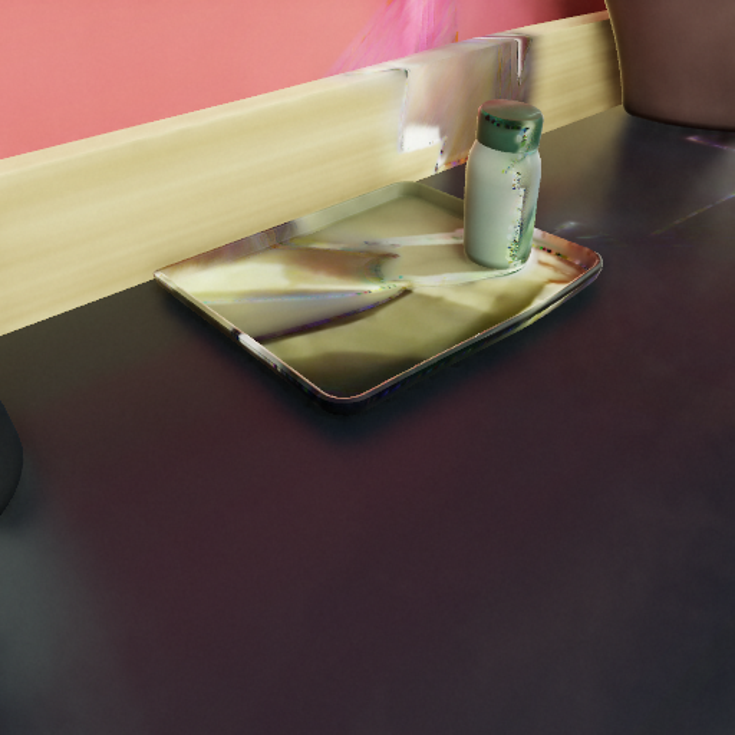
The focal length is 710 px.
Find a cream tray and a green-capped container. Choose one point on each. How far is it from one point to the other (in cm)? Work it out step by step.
Cream tray: at (401, 290), depth ≈ 38.4 cm
Green-capped container: at (501, 185), depth ≈ 36.6 cm
Gap in the image plane ≈ 7.2 cm
Depth gap = 38.4 − 36.6 = 1.8 cm
Total distance = √(gap in the image plane² + depth gap²) = √(7.2² + 1.8²) = 7.4 cm
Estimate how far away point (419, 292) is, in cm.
38.2
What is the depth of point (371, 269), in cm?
40.4
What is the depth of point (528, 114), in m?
0.36
